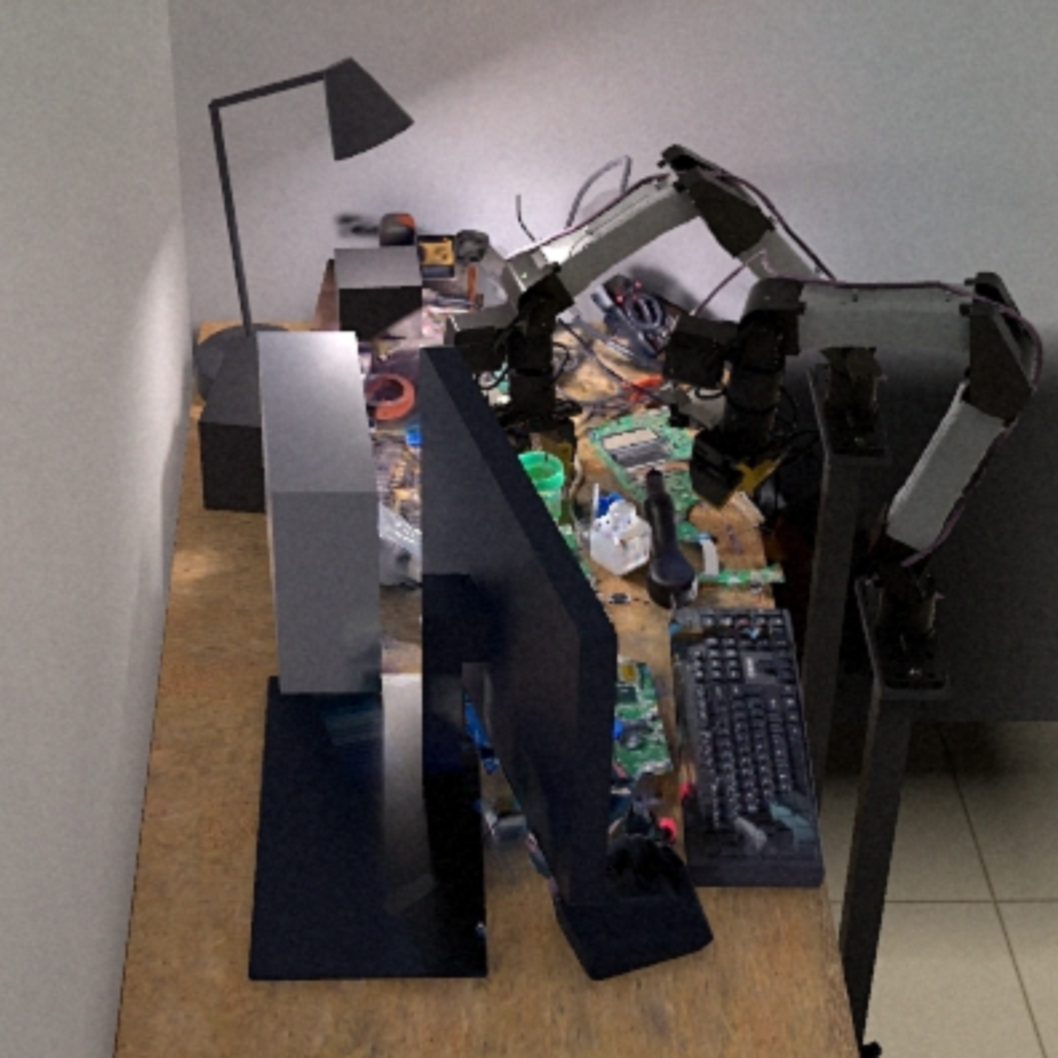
the small parts cabinet near (327, 581) real width (feet) = 0.4
the black keyboard near (757, 786) camera distance (feet) = 8.7
true length of the small parts cabinet near (327, 581) (feet) = 1.4
